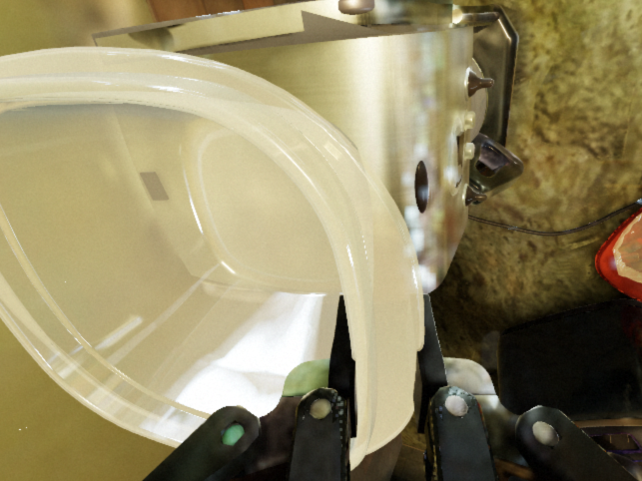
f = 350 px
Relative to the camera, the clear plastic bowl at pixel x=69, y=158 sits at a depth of 6.3 in.
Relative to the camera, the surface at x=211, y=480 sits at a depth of 2.9 in.
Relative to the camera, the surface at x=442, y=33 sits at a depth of 6.6 in.
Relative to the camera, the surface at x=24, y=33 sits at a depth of 9.3 in.
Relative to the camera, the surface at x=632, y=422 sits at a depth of 13.8 in.
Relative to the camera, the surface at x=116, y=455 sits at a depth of 12.2 in.
